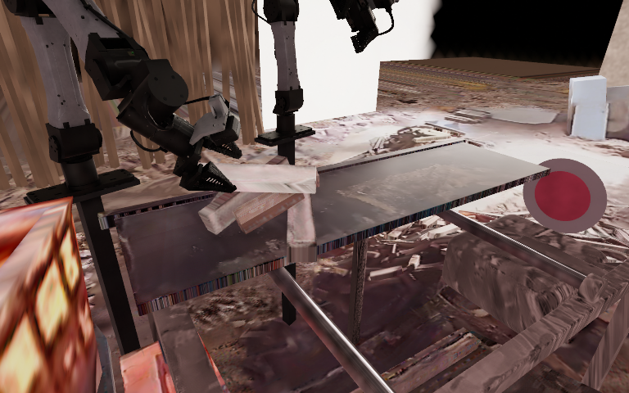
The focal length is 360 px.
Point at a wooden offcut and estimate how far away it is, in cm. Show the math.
Position in the image: (251, 176)
Opposite edges: (264, 192), (265, 164)
Apparent size = sqrt((265 - 264)^2 + (192 - 164)^2) = 28 px
Actual size ≈ 5.3 cm
Distance = focal length * actual size / apparent size = 360 * 5.3 / 28 = 68.1 cm
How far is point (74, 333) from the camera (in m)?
0.534
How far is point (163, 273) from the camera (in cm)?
55.5
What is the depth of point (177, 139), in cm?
57.4
